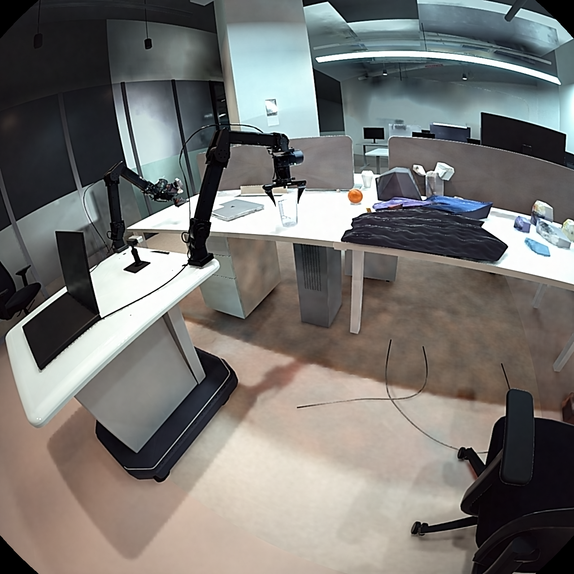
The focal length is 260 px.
how far away is the open laptop seen at (76,311) from the camera in this shot
Answer: around 66.4 centimetres
Less than 200 centimetres between the lens and the white angular block seen at (447,172)?
Answer: yes
Is it the case that the surface at (189,345) lies farther from the camera than the computer tower seen at (320,269)?
Answer: no
If I drew a straight line from the computer tower seen at (320,269) to the white angular block seen at (447,172), how long would it be?
Answer: around 82.9 centimetres
What depth does the camera see the surface at (450,268) at?
Answer: around 199.8 centimetres
Range to the clear container seen at (285,210)?
Answer: around 98.9 centimetres
At what distance from the camera does the surface at (462,358) appear?
Answer: around 121.9 centimetres
The surface at (202,230) or the surface at (444,185): which one is nearer the camera?
Answer: the surface at (202,230)
